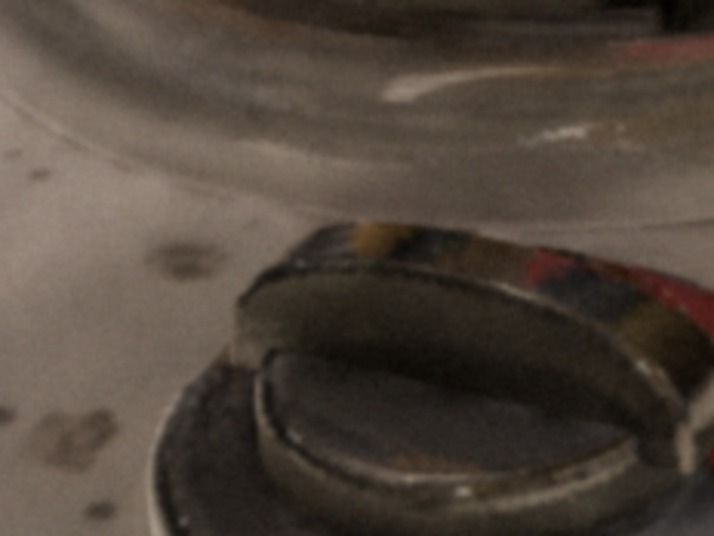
Could you estimate how far the hob knob located at <592, 398> is from the camera? Roughly is fine. Roughly 0.31 metres.
How far does the surface at <383, 328> lie from the point of view of this shot? Roughly is fine. Estimated at 0.32 metres.
distance from camera to the surface at <290, 328>? Roughly is fine. That's 0.32 metres.
If I'm looking through this camera, how far away is the surface at <644, 303>? Roughly is fine. Close to 0.31 metres.
